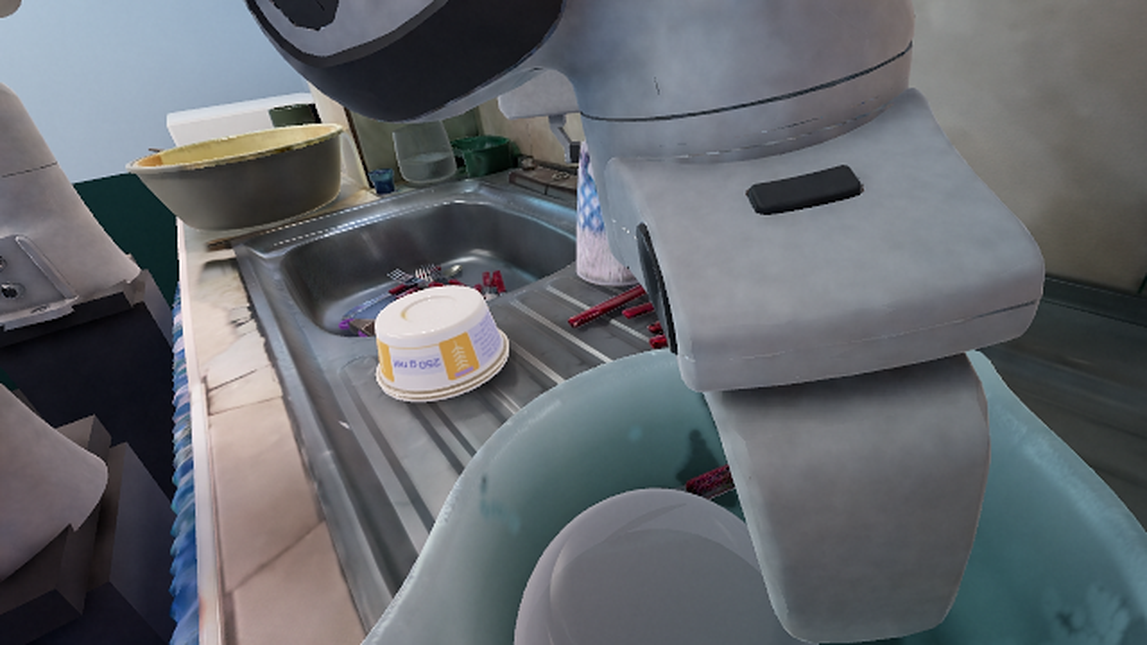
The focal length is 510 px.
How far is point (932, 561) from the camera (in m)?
0.107
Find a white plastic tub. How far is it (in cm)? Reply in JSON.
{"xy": [418, 335], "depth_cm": 37.3}
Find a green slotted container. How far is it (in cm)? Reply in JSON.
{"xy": [472, 153], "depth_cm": 92.0}
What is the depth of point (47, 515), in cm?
26.9
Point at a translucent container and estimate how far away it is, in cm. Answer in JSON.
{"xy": [425, 156], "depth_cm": 91.1}
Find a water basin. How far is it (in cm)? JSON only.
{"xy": [172, 156], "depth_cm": 89.3}
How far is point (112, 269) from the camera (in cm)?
60.5
